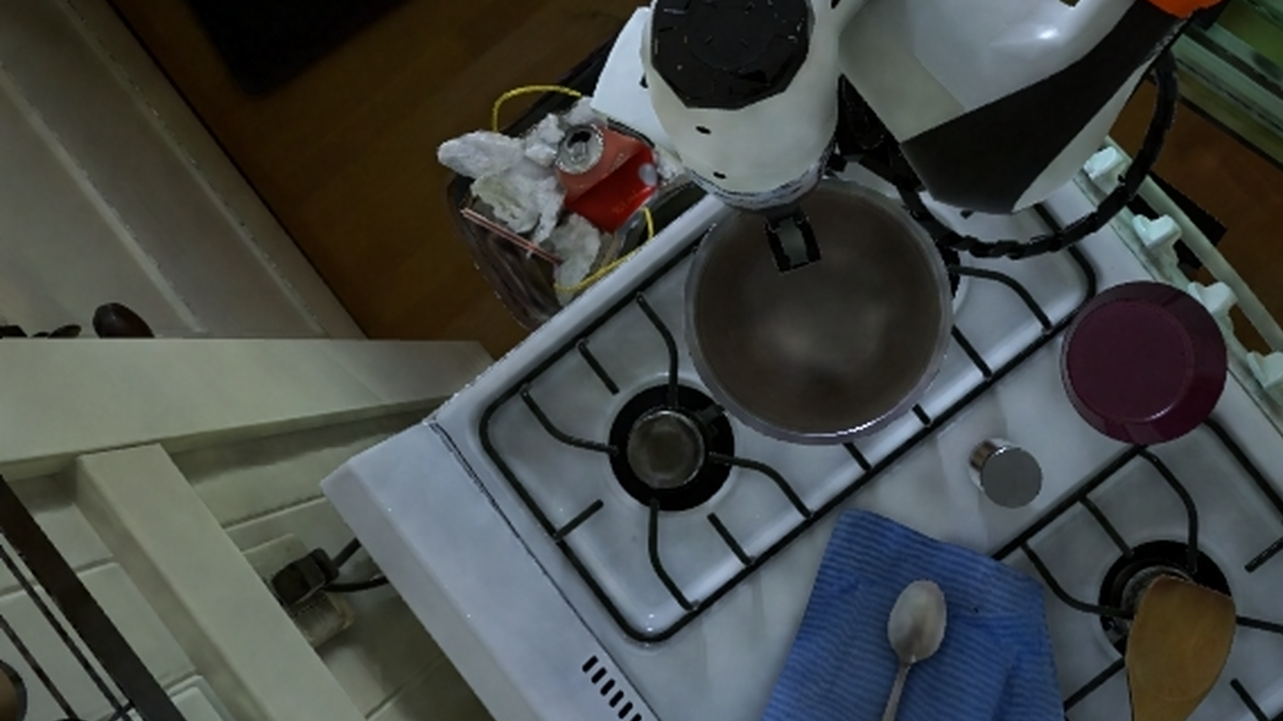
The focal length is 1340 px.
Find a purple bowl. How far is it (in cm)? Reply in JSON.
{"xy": [1150, 340], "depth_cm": 101.5}
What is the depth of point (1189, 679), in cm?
97.4
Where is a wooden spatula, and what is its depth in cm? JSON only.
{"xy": [1159, 676], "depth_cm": 97.7}
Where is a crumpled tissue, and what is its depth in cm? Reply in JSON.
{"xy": [500, 179], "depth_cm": 130.6}
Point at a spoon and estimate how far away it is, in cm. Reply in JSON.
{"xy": [918, 600], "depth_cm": 98.6}
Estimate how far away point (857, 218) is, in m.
0.94
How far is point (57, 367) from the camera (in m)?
0.84
